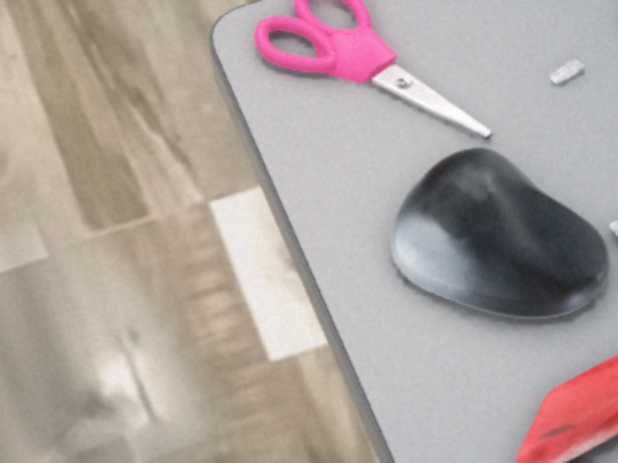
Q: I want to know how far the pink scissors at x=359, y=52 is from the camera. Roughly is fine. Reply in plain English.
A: The distance from the camera to the pink scissors at x=359, y=52 comes out to 49 inches.
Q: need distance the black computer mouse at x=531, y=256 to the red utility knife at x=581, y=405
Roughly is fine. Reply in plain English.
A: The straight-line distance between the black computer mouse at x=531, y=256 and the red utility knife at x=581, y=405 is 3 inches.
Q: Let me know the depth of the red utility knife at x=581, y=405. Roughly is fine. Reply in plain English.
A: Measured from the camera, the red utility knife at x=581, y=405 is 43 inches away.
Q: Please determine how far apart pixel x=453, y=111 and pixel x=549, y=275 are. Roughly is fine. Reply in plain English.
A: The actual distance between pixel x=453, y=111 and pixel x=549, y=275 is close to 5 inches.
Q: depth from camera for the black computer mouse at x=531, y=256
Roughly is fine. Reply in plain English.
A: From the look of it, the black computer mouse at x=531, y=256 is 45 inches from the camera.
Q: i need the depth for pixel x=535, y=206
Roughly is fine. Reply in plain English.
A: In camera coordinates, pixel x=535, y=206 has a depth of 45 inches.
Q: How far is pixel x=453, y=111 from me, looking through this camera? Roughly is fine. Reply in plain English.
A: The camera sees pixel x=453, y=111 at a depth of 48 inches.
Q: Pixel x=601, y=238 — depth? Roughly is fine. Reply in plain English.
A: Looking through the camera, pixel x=601, y=238 is about 46 inches away.
